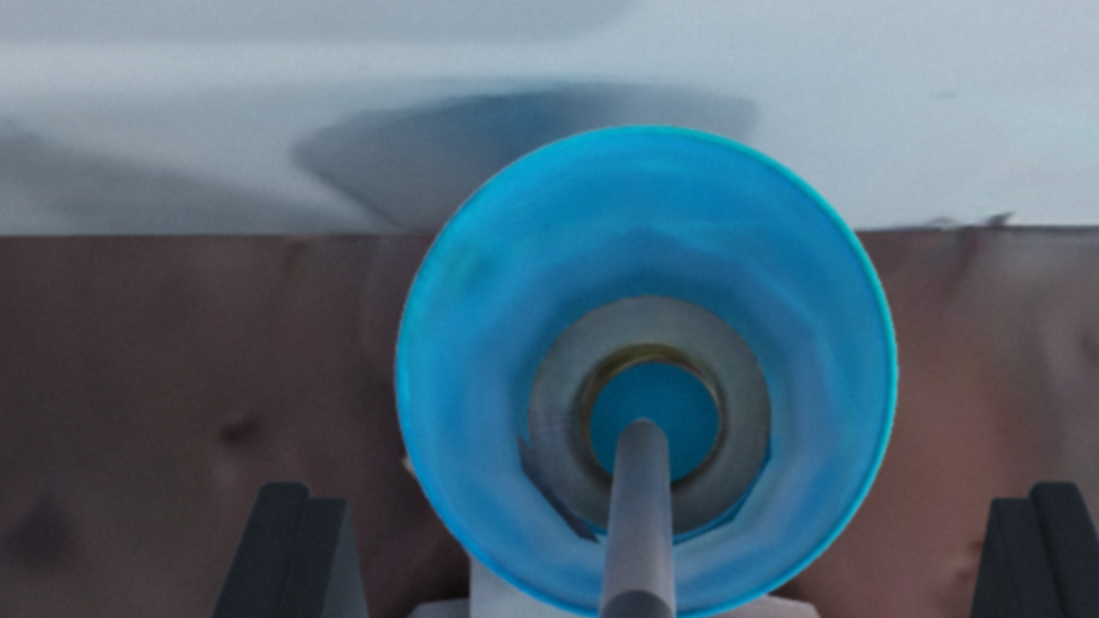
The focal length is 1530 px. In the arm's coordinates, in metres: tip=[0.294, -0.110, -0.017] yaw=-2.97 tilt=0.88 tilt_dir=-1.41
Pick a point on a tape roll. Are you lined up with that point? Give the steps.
Tape roll: at (579, 356)
Going straight down, the gripper lands at: (660, 590)
Gap right in the picture ≈ -0.015 m
Gap up in the picture ≈ 0.045 m
Picture right, in the arm's axes = (cos(yaw), sin(yaw)) = (cos(-2.97), sin(-2.97)) = (-0.985, -0.171)
Picture up, in the arm's axes = (-sin(yaw), cos(yaw)) = (0.171, -0.985)
Move = gap right × picture right + gap up × picture up = -0.015 × (-0.985, -0.171) + 0.045 × (0.171, -0.985) = (0.022, -0.042) m
Goal = tip + move = (0.294, -0.110) + (0.022, -0.042) = (0.316, -0.152) m
Distance to move = √(0.022² + (-0.042)²) = 0.047 m
Lined up (within 0.02 m)? 0.047 ≥ 0.02, so no
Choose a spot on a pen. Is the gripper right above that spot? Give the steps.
Pen: at (635, 547)
Going straight down, the gripper lands at: (660, 590)
Gap right in the picture ≈ -0.003 m
Gap up in the picture ≈ 0.007 m
Picture right, in the arm's axes = (cos(yaw), sin(yaw)) = (cos(-2.97), sin(-2.97)) = (-0.985, -0.171)
Picture up, in the arm's axes = (-sin(yaw), cos(yaw)) = (0.171, -0.985)
Move = gap right × picture right + gap up × picture up = -0.003 × (-0.985, -0.171) + 0.007 × (0.171, -0.985) = (0.004, -0.006) m
Goal = tip + move = (0.294, -0.110) + (0.004, -0.006) = (0.298, -0.116) m
Distance to move = √(0.004² + (-0.006)²) = 0.007 m
Lined up (within 0.02 m)? 0.007 < 0.02, so yes
